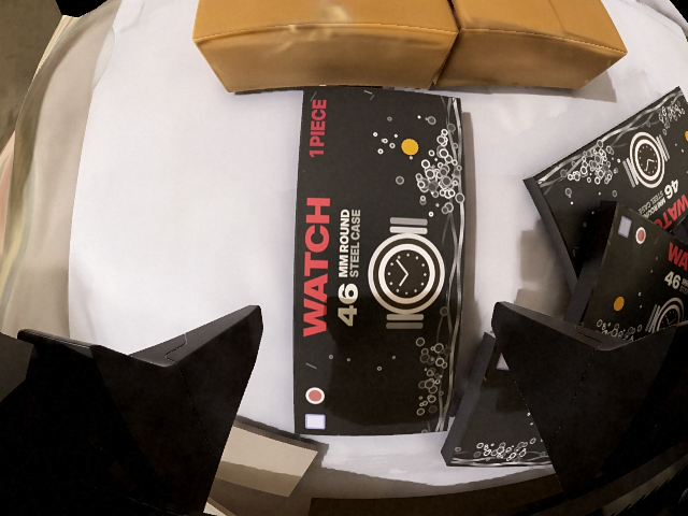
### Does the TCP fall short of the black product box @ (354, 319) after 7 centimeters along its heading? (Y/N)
N

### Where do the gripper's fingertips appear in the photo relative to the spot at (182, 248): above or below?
The gripper's fingertips appear below the spot at (182, 248) in the photo.

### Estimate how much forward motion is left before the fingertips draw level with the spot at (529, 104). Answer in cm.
8.5 centimeters along the approach axis.

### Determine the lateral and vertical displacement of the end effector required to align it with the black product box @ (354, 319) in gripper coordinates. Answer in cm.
Go 0.9 centimeters to the left and 1.6 centimeters down.

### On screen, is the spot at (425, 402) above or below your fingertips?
The spot at (425, 402) appears below the fingertips in the picture.

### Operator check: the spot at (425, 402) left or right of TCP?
Right, I think.

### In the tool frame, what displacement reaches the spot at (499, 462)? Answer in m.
In the tool frame, the offset from the fingertips to the spot at (499, 462) is 0.083 meters to the right, 0.111 meters down and 0.006 meters forward.

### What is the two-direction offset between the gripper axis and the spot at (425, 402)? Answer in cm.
The in-plane displacement from the gripper axis to the spot at (425, 402) amounts to 2.8 centimeters to the right and 6.0 centimeters down.

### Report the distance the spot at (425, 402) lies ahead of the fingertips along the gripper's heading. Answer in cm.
1.9 centimeters along the approach axis.

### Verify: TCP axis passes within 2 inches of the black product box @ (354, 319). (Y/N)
Y

